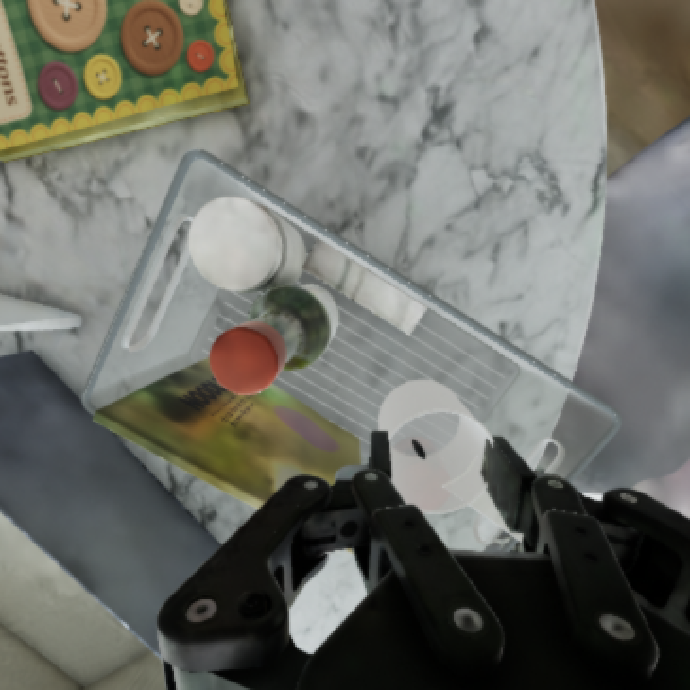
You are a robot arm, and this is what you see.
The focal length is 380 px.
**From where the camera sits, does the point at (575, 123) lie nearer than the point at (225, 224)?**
no

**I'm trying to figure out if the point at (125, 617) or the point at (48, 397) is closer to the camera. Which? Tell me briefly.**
It looks like the point at (125, 617) is nearer.

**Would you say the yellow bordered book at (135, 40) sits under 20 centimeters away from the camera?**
no

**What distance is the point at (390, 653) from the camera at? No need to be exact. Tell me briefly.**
About 6 centimeters.

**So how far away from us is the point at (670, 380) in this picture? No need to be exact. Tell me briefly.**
The point at (670, 380) sits about 60 centimeters away.

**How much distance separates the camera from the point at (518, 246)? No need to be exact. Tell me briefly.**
31 centimeters or so.

